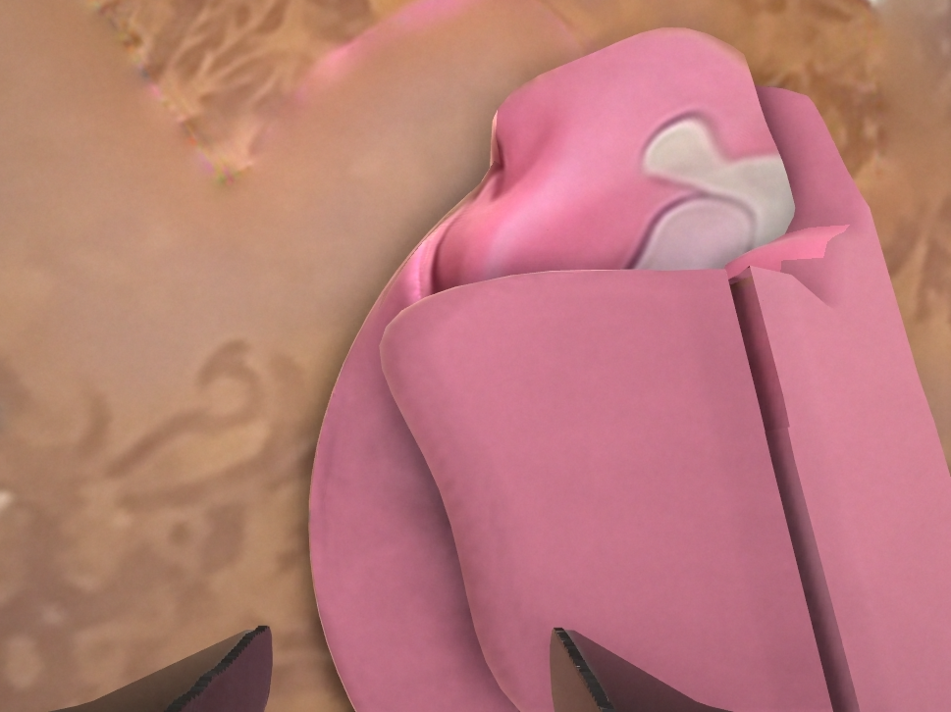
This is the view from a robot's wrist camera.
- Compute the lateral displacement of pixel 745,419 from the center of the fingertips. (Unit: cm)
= right: 5.1
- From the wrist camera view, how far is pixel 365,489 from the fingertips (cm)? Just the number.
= 9.1
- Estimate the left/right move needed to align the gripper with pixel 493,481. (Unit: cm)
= right: 1.2
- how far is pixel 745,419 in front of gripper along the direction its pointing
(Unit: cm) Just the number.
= 4.2
